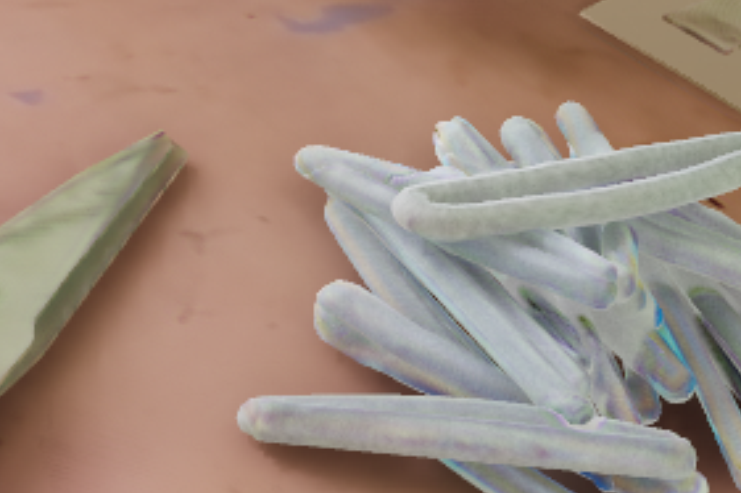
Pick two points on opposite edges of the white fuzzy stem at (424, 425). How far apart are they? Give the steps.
Physical span: about 8.5 cm
Opposite edges: (240, 408), (693, 450)
Apparent span = sqrt((693 - 240)^2 + (450 - 408)^2) = 455 px
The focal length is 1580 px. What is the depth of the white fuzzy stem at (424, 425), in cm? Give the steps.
Distance from the camera = focal length * physical span / apparent span = 1580 * 8.5 / 455 = 29.5 cm
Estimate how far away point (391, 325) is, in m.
0.309
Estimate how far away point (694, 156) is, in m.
0.346
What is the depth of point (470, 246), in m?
0.319
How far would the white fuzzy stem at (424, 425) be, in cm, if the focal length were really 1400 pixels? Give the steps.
Distance from the camera = focal length * physical span / apparent span = 1400 * 8.5 / 455 = 26.2 cm
